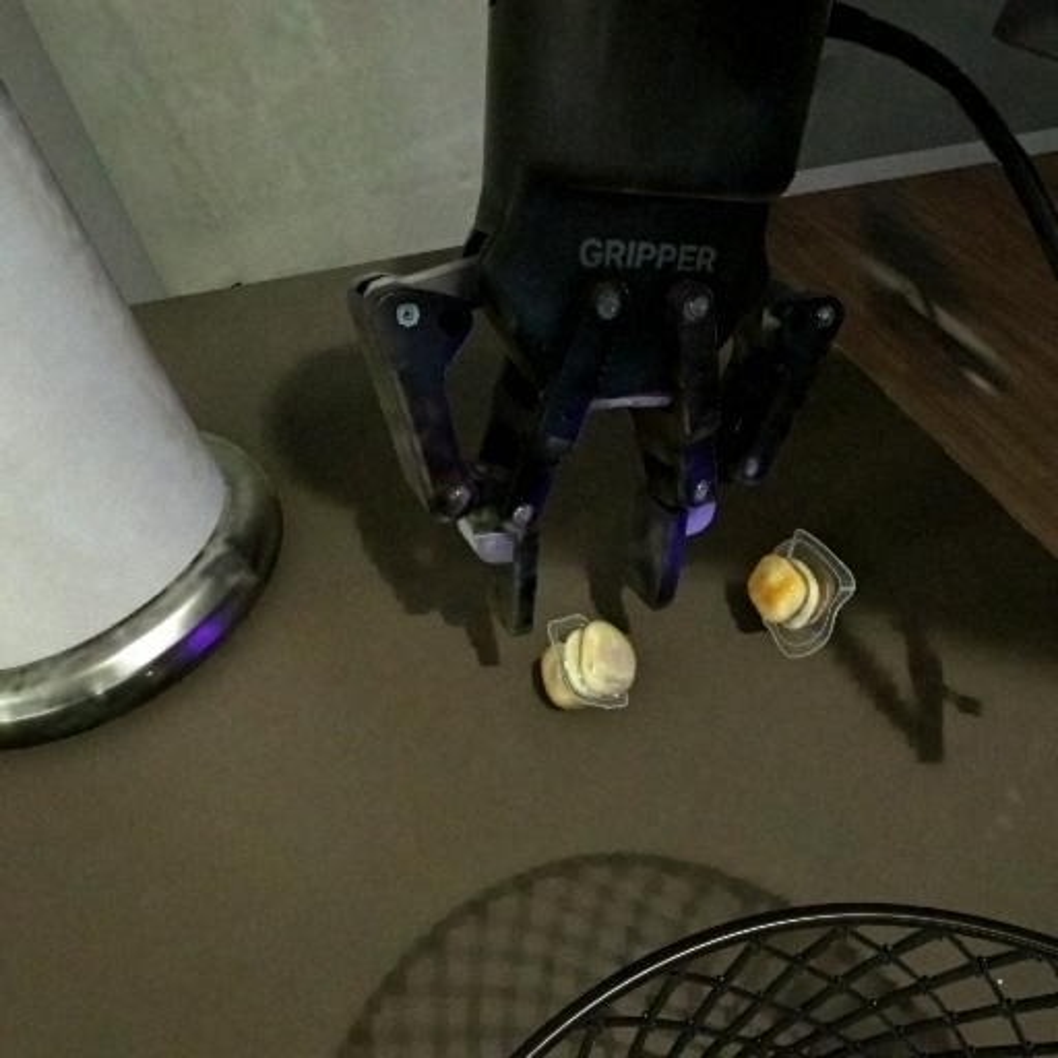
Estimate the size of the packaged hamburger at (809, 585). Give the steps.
Actual size: about 3.8 cm
Endpoints: (767, 628), (837, 558)
Apparent size = sqrt((837 - 767)^2 + (628 - 558)^2) = 99 px
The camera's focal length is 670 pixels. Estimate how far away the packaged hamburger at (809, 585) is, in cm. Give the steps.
Depth = focal length * actual size / apparent size = 670 * 3.8 / 99 = 25.7 cm
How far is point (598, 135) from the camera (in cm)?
13.1
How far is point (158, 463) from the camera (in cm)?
24.6
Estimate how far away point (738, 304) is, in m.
0.181
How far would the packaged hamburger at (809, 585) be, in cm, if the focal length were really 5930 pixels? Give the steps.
Depth = focal length * actual size / apparent size = 5930 * 3.8 / 99 = 227.6 cm
